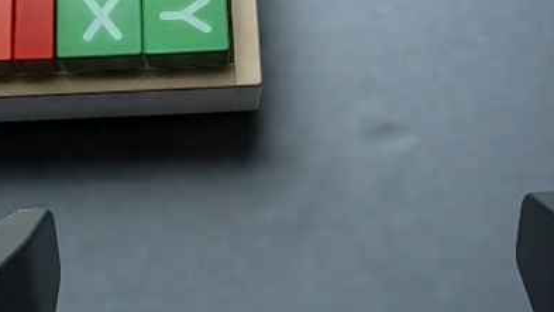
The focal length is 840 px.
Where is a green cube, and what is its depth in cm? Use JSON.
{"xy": [192, 9], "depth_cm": 28.7}
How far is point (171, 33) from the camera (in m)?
0.285
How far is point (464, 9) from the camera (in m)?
0.323
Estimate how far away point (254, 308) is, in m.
0.298
